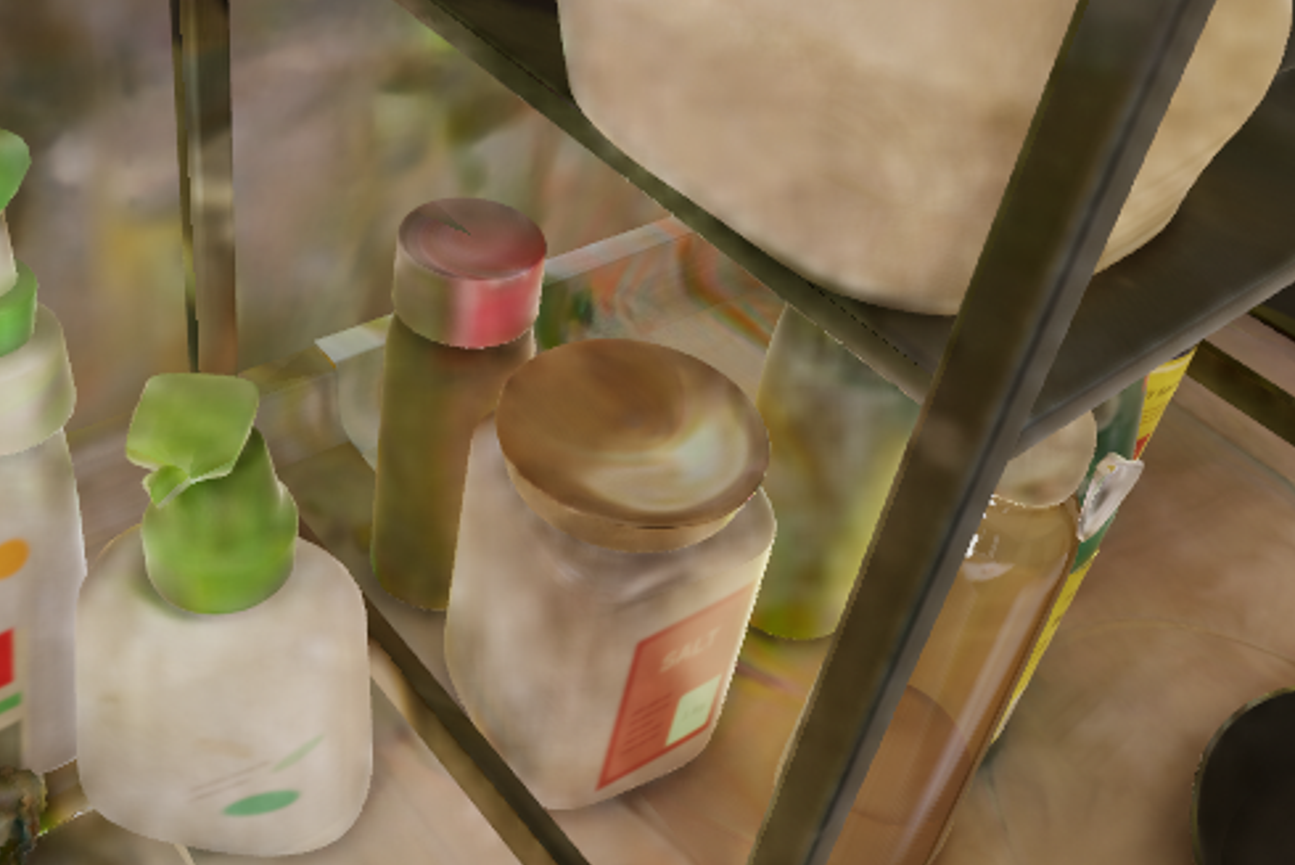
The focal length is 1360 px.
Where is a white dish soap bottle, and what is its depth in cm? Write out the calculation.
Location: (255, 728)
Endpoints: (74, 618), (364, 611)
Apparent size = √((364 - 74)² + (618 - 611)²) = 290 px
True size ≈ 8.9 cm
Distance = focal length × true size / apparent size = 1360 × 8.9 / 290 = 41.7 cm
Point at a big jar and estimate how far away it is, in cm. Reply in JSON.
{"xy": [635, 630], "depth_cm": 45.6}
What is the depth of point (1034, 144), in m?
0.221
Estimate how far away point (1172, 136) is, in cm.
27.8
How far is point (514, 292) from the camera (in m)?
0.486
